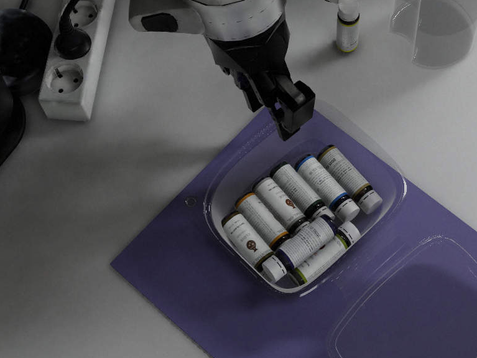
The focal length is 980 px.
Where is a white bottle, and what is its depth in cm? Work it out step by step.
Pixel: (325, 183)
Opposite edges: (299, 158), (341, 204)
Size in the image = √((341 − 299)² + (204 − 158)²) = 62 px
Actual size ≈ 6.4 cm
Depth = focal length × actual size / size in the image = 980 × 6.4 / 62 = 101.2 cm
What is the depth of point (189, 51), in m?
1.08
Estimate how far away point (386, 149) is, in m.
1.03
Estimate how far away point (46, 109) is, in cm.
102.3
